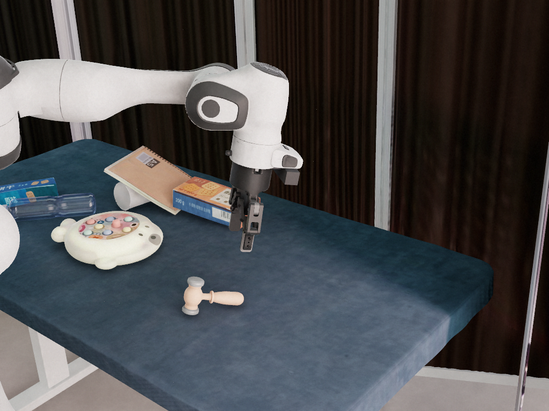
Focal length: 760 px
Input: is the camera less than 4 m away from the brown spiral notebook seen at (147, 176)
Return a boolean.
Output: True
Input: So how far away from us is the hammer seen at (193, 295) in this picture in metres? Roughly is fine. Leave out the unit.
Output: 1.5
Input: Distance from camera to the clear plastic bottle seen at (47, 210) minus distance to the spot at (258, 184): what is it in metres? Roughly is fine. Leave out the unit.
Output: 0.5
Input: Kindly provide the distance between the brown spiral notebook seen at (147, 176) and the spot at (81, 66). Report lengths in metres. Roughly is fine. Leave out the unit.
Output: 0.6
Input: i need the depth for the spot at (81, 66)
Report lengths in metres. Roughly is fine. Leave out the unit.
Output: 1.3
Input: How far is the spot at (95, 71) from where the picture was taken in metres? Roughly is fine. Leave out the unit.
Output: 1.3
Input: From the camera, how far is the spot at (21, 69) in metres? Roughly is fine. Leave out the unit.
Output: 1.3
